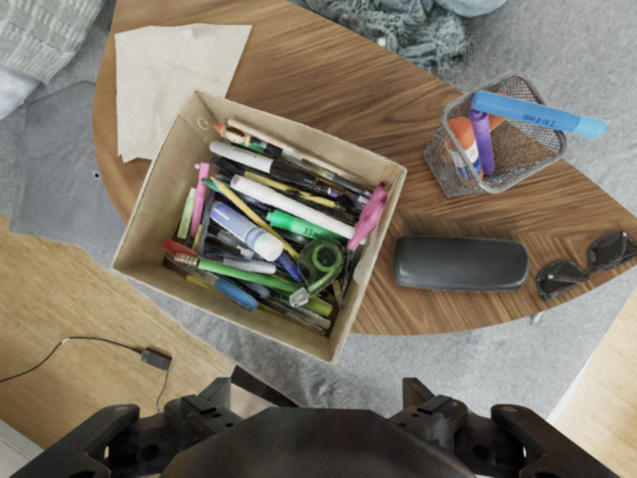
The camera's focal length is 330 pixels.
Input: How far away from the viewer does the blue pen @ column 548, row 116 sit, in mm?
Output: approximately 305 millimeters
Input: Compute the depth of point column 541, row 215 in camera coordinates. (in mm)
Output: approximately 423 millimeters
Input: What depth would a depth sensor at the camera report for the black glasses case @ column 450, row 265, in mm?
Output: approximately 384 millimeters
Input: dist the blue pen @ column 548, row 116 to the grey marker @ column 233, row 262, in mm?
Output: approximately 332 millimeters
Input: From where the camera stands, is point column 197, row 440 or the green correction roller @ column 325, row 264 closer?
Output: point column 197, row 440
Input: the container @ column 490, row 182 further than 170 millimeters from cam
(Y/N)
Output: Y
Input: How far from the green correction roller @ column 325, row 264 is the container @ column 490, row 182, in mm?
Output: approximately 208 millimeters
